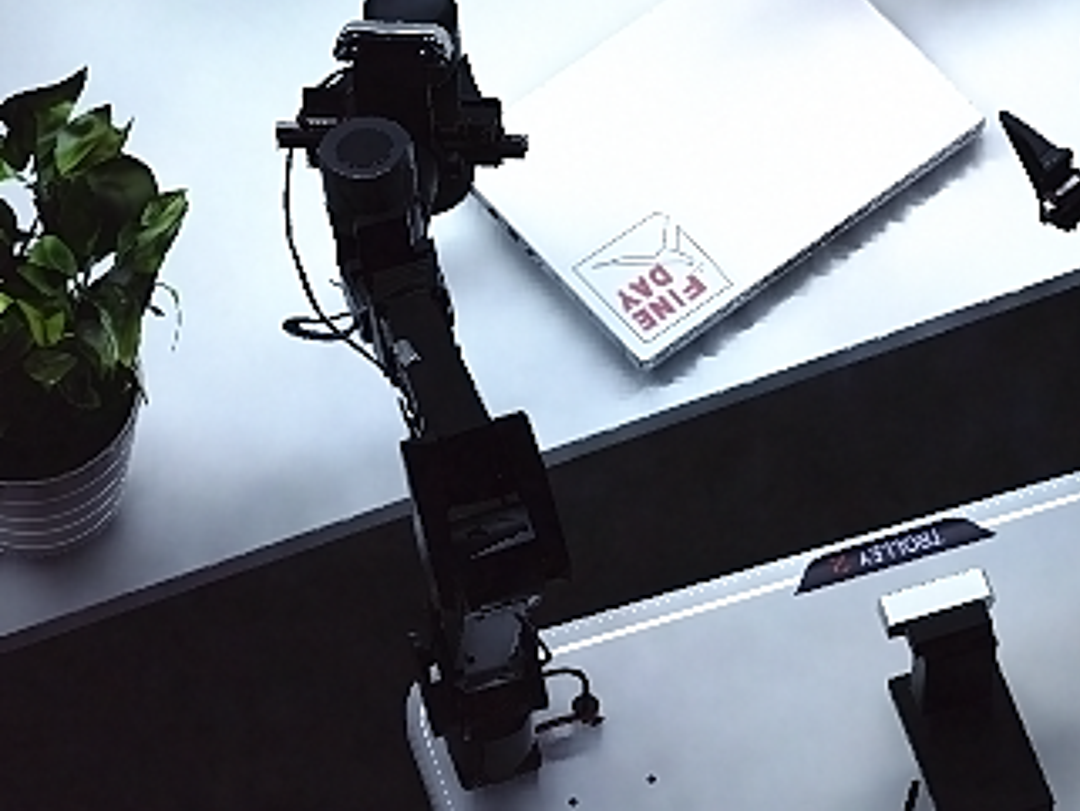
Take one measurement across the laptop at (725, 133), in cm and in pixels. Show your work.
Actual size ≈ 32.2 cm
Edge pixels: (541, 265), (887, 18)
Apparent size = √((887 − 541)² + (265 − 18)²) = 425 px
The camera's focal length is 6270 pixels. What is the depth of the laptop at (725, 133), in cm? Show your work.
Distance = focal length × actual size ÷ apparent size = 6270 × 32.2 ÷ 425 = 475.0 cm
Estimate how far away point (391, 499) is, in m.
4.356
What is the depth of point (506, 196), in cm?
446.1
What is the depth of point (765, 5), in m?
4.553
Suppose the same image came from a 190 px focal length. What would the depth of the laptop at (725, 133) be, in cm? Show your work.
Distance = focal length × actual size ÷ apparent size = 190 × 32.2 ÷ 425 = 14.4 cm
